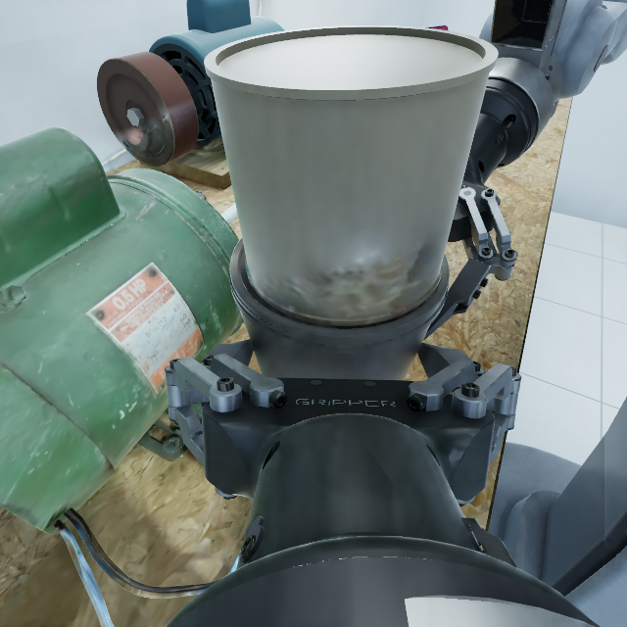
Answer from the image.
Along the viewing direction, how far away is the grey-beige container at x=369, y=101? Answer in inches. 4.3
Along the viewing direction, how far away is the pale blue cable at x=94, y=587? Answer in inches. 8.2
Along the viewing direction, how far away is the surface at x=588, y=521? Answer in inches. 19.3
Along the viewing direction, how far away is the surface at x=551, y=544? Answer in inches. 24.3
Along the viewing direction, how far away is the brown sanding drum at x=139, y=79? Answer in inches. 19.9
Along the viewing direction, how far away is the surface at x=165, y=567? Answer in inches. 10.0
